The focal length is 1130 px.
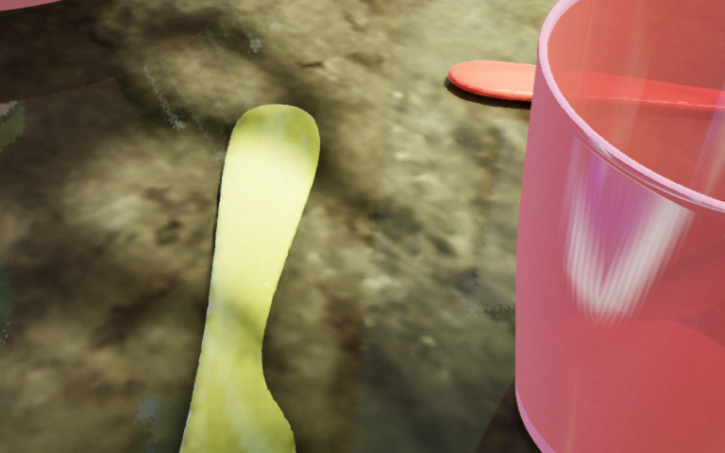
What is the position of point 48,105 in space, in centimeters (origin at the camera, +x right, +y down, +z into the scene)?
(-8.4, -3.2, 30.3)

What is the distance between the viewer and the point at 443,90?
322 millimetres

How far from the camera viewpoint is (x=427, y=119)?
0.311 m

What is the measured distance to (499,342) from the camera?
0.250 metres

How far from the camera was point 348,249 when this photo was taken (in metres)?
0.269

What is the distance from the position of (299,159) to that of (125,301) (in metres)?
0.061

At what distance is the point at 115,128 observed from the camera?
0.975 feet

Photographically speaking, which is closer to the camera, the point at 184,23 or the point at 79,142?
the point at 79,142

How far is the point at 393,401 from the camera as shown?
0.772 ft

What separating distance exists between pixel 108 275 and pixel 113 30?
0.103 metres

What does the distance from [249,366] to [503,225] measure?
8.0 cm

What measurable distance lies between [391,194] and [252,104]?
0.052 metres

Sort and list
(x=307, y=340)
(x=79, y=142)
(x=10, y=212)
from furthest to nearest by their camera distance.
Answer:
(x=79, y=142), (x=10, y=212), (x=307, y=340)

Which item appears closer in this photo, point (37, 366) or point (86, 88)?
point (37, 366)

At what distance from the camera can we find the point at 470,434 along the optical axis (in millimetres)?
230

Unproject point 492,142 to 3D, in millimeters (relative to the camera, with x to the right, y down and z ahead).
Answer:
(35, -23, 305)

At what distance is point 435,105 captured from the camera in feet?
1.037
